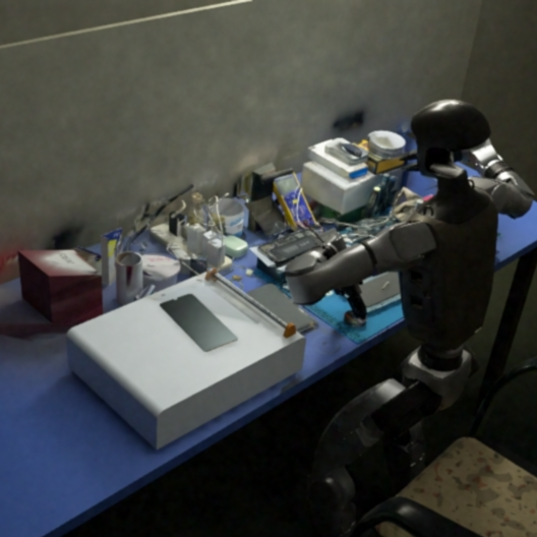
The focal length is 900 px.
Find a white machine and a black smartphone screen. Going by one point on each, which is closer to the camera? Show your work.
White machine: at (195, 386), depth ≈ 152.7 cm
Black smartphone screen: at (190, 311), depth ≈ 168.6 cm
Comparison: 152.7 < 168.6
Answer: white machine
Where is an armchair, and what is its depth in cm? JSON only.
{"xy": [516, 515], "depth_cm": 190.3}
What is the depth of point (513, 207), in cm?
188.8
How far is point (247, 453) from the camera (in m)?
2.565
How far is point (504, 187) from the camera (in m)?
1.809
